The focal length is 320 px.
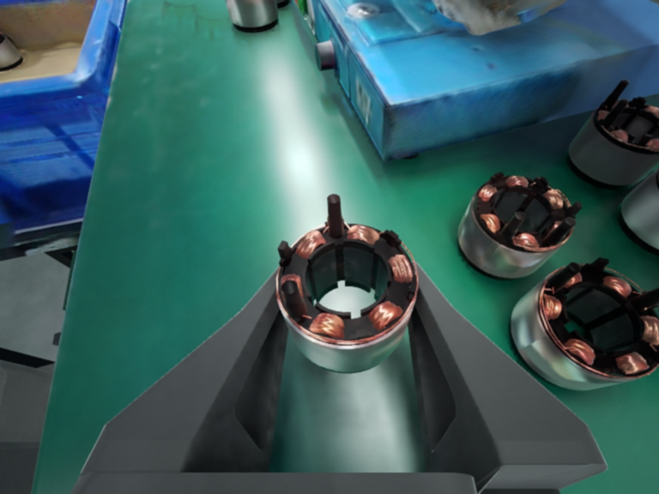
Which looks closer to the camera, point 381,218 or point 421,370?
point 421,370

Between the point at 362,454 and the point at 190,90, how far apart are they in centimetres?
29.8

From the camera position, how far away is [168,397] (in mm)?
70

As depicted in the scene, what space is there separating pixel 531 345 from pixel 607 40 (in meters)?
0.198

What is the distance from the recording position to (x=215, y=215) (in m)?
0.209

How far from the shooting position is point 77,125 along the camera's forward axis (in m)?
0.339

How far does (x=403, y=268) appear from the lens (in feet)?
0.353

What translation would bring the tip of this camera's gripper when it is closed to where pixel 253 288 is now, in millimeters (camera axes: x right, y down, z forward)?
(-49, 12, 49)

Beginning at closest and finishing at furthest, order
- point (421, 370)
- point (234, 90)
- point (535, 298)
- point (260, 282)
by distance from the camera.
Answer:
1. point (421, 370)
2. point (535, 298)
3. point (260, 282)
4. point (234, 90)

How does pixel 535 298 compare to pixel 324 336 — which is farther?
pixel 535 298

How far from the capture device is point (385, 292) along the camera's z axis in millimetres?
103

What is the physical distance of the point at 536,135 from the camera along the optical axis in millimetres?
229

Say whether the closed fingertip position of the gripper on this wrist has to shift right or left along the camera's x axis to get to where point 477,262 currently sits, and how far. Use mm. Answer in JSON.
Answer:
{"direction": "right", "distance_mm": 73}

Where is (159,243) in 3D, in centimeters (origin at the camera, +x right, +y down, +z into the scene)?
(-10.1, -0.2, 20.0)

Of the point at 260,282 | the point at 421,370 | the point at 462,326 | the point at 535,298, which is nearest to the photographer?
the point at 462,326

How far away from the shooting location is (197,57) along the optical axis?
31.1 cm

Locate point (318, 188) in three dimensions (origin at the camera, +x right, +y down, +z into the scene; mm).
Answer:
(-6, -39, 215)

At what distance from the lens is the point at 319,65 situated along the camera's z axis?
23.5cm

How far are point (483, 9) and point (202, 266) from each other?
22.6cm

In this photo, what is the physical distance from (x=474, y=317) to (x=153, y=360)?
163mm

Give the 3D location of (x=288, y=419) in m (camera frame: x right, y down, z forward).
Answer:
(-0.018, 0.078, 0.144)

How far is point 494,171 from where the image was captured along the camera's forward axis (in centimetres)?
21.3

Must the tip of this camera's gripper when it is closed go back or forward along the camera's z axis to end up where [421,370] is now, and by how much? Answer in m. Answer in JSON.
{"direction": "back", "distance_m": 0.022}

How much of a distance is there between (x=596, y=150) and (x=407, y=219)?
0.126 meters

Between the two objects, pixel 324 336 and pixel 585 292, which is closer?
pixel 324 336

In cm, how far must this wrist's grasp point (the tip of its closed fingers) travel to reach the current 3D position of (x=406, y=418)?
7.2

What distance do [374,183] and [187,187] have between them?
126mm
